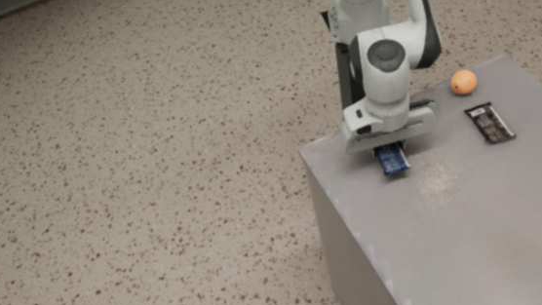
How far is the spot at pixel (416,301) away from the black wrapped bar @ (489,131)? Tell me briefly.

Straight line: 0.444 m.

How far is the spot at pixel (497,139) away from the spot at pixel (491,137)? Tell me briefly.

Straight line: 0.013 m.

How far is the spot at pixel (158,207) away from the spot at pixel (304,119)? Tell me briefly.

Straight line: 0.812 m.

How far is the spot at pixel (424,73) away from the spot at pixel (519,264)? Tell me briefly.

Straight line: 1.685 m.

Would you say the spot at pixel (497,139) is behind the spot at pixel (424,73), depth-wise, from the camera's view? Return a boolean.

false

